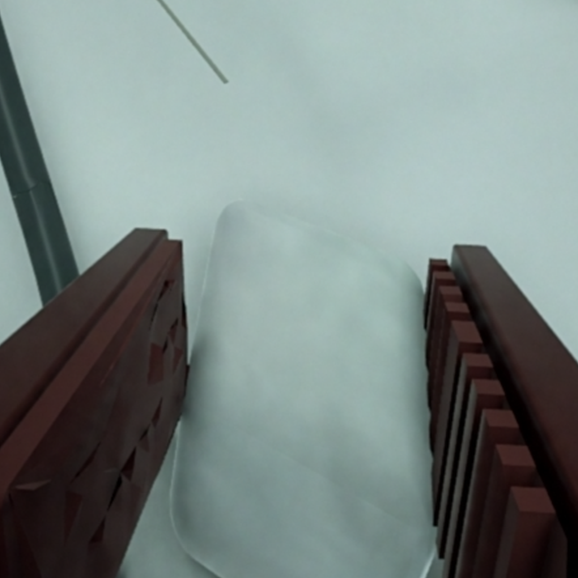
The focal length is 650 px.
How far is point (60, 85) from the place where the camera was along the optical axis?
0.458 ft

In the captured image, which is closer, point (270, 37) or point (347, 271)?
point (347, 271)

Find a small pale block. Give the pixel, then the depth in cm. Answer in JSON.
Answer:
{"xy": [313, 538], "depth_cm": 6.8}

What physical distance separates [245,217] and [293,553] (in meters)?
0.042

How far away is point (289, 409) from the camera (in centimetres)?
7.0

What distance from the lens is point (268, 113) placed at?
133 millimetres

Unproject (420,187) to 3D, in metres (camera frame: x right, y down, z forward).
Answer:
(0.025, -0.019, 0.120)

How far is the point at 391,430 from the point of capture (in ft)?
0.218

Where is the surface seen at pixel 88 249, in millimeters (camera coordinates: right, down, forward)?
(-35, -7, 115)

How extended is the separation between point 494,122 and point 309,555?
96mm

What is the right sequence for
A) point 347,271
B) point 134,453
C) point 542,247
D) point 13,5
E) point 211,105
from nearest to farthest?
point 134,453 → point 347,271 → point 542,247 → point 211,105 → point 13,5

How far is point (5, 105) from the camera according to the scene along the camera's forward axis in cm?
10.1

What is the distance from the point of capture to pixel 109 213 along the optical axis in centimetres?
11.9

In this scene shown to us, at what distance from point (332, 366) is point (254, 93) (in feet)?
0.271

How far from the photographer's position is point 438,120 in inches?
5.14

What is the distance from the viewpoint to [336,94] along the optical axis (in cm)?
13.6

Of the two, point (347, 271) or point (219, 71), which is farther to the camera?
point (219, 71)

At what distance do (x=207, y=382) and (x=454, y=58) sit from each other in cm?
10.2
